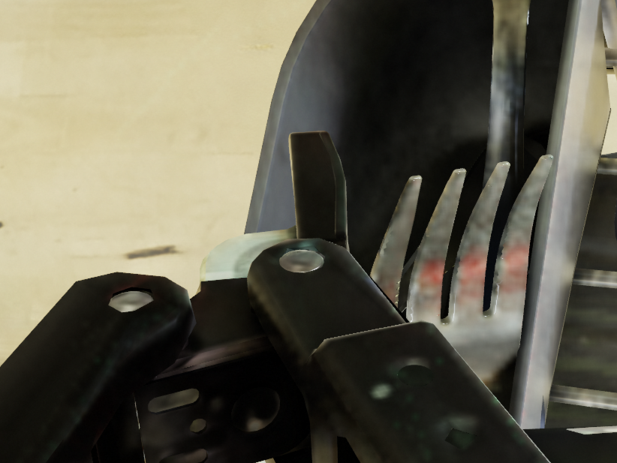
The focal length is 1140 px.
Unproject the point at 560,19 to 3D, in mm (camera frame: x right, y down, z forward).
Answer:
(53, -45, 241)

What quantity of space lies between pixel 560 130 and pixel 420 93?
61 mm

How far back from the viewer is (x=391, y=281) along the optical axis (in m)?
0.17

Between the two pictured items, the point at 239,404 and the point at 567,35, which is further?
the point at 567,35

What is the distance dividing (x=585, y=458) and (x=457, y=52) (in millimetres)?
162

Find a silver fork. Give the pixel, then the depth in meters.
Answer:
(468, 332), 0.183 meters

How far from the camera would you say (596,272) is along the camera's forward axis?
0.952 feet

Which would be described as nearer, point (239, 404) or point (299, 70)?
point (239, 404)

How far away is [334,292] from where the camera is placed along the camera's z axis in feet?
0.38

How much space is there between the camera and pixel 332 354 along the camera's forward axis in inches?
3.93

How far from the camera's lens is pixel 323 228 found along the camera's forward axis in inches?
5.34

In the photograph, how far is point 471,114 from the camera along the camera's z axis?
275 mm

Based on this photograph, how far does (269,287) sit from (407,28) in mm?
127

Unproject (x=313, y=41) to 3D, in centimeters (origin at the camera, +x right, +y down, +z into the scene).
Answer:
(0.1, -3.6, 21.6)

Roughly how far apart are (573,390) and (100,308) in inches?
7.58

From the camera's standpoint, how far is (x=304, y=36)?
21.4 centimetres

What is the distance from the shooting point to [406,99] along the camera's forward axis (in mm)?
248

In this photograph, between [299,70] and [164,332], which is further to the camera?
[299,70]
